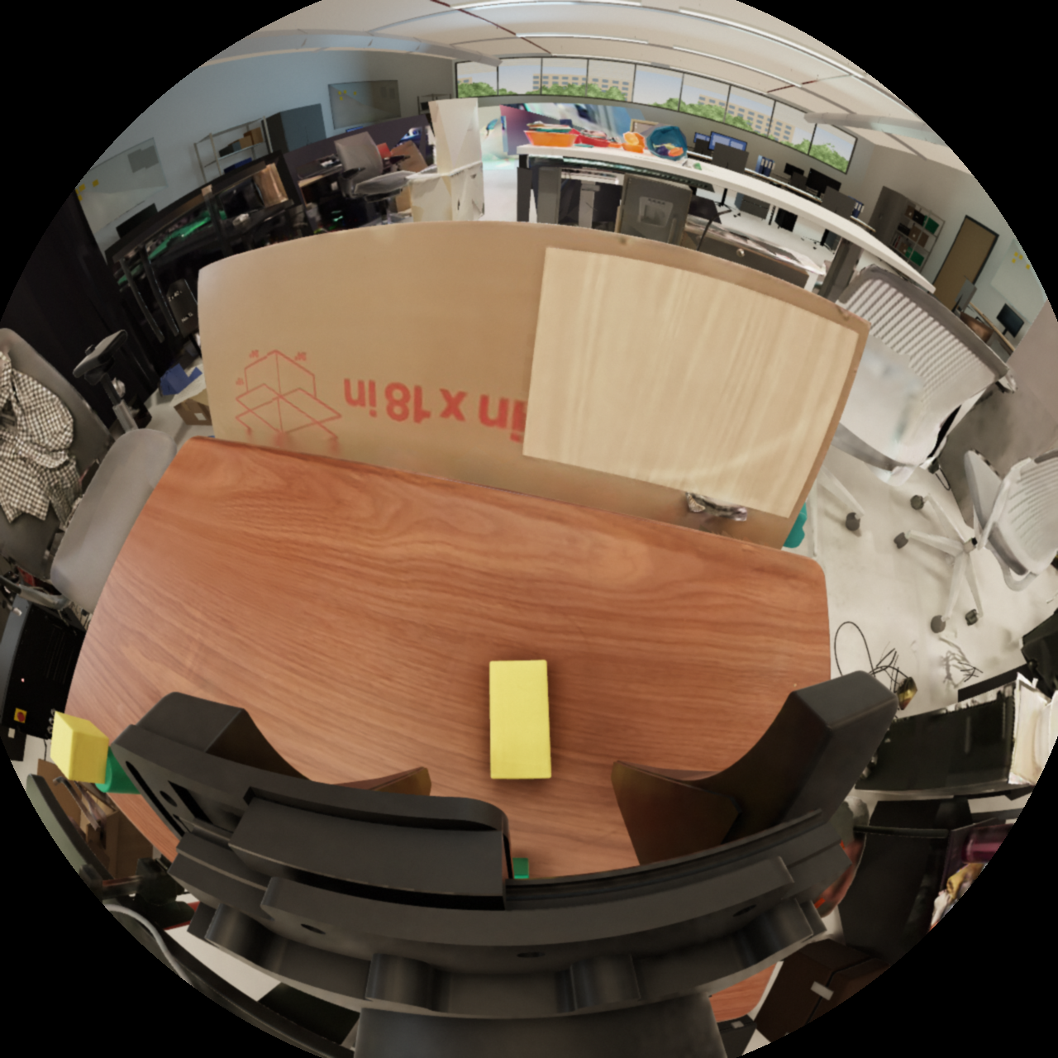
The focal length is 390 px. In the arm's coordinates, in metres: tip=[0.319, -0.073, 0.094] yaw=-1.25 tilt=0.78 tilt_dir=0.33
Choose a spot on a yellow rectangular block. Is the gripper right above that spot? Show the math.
Yellow rectangular block: pixel (519, 748)
Where the gripper would land: (521, 769)
Error right in the picture ~ -0.001 m
Error up in the picture ~ 0.011 m
Picture right, in the arm's axes = (cos(yaw), sin(yaw)) = (cos(-1.25), sin(-1.25)) = (0.315, -0.949)
Picture up, in the arm's axes = (-sin(yaw), cos(yaw)) = (0.949, 0.315)
Move = error right * picture right + error up * picture up = -0.001 * (0.315, -0.949) + 0.011 * (0.949, 0.315) = (0.010, 0.004) m
Target = tip + move = (0.319, -0.073) + (0.010, 0.004) = (0.329, -0.069) m
Length of the move = sqrt(0.010**2 + 0.004**2) = 0.011 m
Lined up (within 0.02 m)? 0.011 < 0.02, so yes
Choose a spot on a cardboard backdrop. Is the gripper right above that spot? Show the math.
Cardboard backdrop: pixel (351, 349)
Where the gripper would land: (521, 769)
Error right in the picture ~ -0.126 m
Error up in the picture ~ 0.284 m
Picture right, in the arm's axes = (cos(yaw), sin(yaw)) = (cos(-1.25), sin(-1.25)) = (0.315, -0.949)
Picture up, in the arm's axes = (-sin(yaw), cos(yaw)) = (0.949, 0.315)
Move = error right * picture right + error up * picture up = -0.126 * (0.315, -0.949) + 0.284 * (0.949, 0.315) = (0.230, 0.209) m
Target = tip + move = (0.319, -0.073) + (0.230, 0.209) = (0.549, 0.136) m
Length of the move = sqrt(0.230**2 + 0.209**2) = 0.311 m
Lined up (within 0.02 m)? 0.311 >= 0.02, so no
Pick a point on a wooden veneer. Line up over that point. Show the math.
Wooden veneer: pixel (686, 343)
Where the gripper would land: (521, 769)
Error right in the picture ~ 0.113 m
Error up in the picture ~ 0.224 m
Picture right, in the arm's axes = (cos(yaw), sin(yaw)) = (cos(-1.25), sin(-1.25)) = (0.315, -0.949)
Picture up, in the arm's axes = (-sin(yaw), cos(yaw)) = (0.949, 0.315)
Move = error right * picture right + error up * picture up = 0.113 * (0.315, -0.949) + 0.224 * (0.949, 0.315) = (0.248, -0.037) m
Target = tip + move = (0.319, -0.073) + (0.248, -0.037) = (0.567, -0.110) m
Length of the move = sqrt(0.248**2 + (-0.037)**2) = 0.251 m
Lined up to begin with (within 0.02 m)? 0.251 >= 0.02, so no
